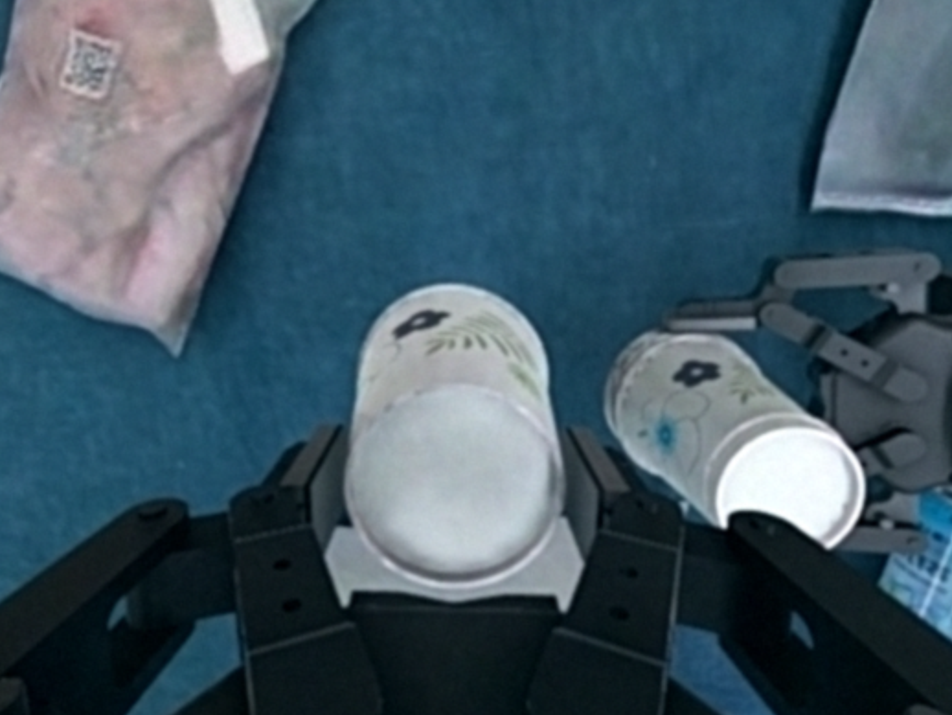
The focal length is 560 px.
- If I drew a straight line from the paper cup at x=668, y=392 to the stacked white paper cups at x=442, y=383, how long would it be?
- 14.7 cm
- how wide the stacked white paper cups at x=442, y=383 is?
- 5.0 cm
